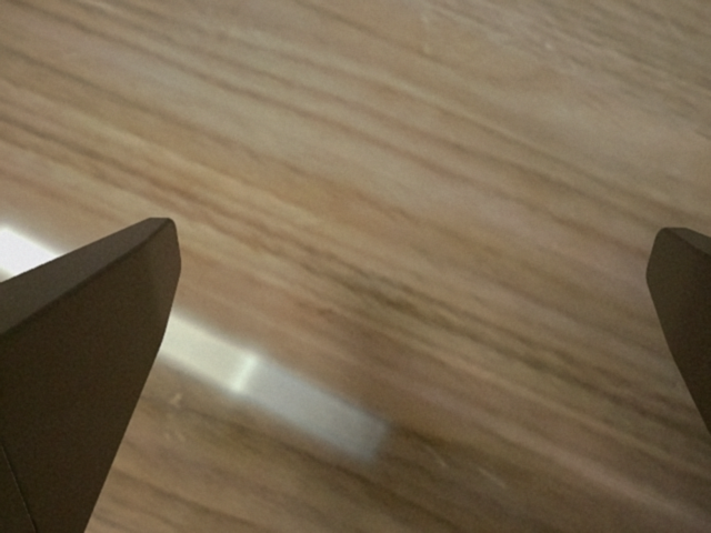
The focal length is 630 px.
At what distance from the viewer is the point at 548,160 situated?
166 millimetres

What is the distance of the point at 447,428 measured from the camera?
16.0 centimetres

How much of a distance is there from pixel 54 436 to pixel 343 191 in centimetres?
10.4

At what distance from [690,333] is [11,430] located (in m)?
0.093

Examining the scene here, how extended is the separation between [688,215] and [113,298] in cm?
14.3

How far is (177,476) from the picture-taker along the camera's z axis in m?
0.161

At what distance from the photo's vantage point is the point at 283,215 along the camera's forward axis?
166mm

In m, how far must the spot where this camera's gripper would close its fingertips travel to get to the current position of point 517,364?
0.065

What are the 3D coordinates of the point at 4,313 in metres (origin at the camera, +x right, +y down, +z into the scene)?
(-0.039, 0.005, 0.070)

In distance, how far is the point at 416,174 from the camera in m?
0.166

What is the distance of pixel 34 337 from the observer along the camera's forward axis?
7.0 cm

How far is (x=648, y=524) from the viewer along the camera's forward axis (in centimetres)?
15.7

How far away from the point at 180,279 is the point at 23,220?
4.5 cm

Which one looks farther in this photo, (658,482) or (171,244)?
(658,482)

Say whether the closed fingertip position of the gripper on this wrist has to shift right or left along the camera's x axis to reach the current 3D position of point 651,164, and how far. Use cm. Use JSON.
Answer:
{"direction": "right", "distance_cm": 6.7}

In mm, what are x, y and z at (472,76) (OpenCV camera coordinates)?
(31, -51, 168)

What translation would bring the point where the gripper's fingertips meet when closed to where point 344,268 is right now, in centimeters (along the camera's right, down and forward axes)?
(-1.3, 0.3, 5.3)

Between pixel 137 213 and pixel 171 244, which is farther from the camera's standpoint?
pixel 137 213

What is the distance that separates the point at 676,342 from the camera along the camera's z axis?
10.0cm

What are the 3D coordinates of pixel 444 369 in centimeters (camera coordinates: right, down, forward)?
(2.3, 2.6, 16.1)

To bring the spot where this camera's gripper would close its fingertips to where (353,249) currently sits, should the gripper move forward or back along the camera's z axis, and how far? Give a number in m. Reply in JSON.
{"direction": "forward", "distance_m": 0.054}

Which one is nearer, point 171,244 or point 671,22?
point 171,244

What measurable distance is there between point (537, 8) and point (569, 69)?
19 millimetres

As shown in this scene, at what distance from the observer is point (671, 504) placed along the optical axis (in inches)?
6.17
